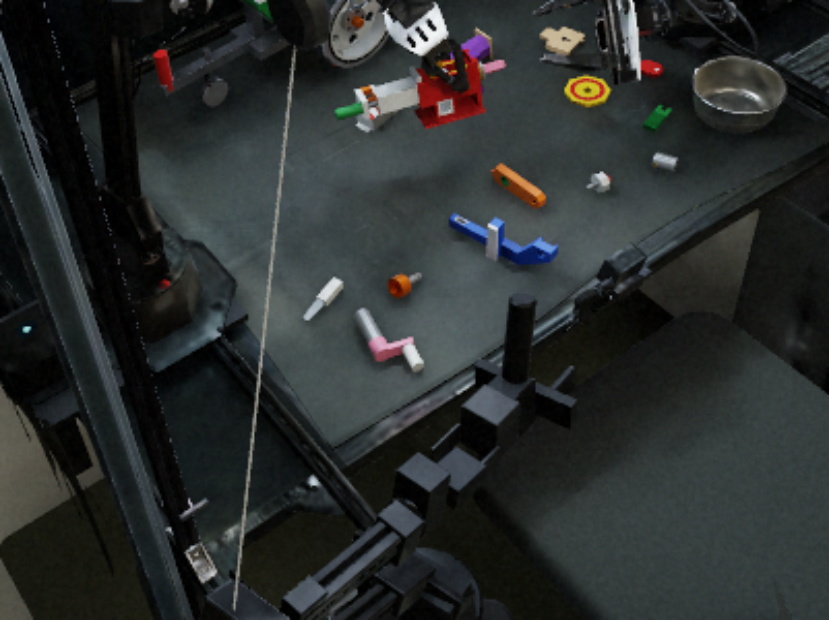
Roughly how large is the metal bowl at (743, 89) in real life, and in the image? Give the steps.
Actual size ~ 11.6 cm
Edge pixels: (695, 94), (787, 94)
Size in the image = 787 - 695 = 92 px
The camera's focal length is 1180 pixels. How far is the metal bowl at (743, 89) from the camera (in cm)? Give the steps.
Distance from the camera = focal length * actual size / size in the image = 1180 * 11.6 / 92 = 148.8 cm
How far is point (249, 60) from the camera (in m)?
1.79
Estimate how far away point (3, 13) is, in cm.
162.7
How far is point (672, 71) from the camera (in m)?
1.66
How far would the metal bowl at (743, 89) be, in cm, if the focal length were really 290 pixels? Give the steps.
Distance from the camera = focal length * actual size / size in the image = 290 * 11.6 / 92 = 36.6 cm
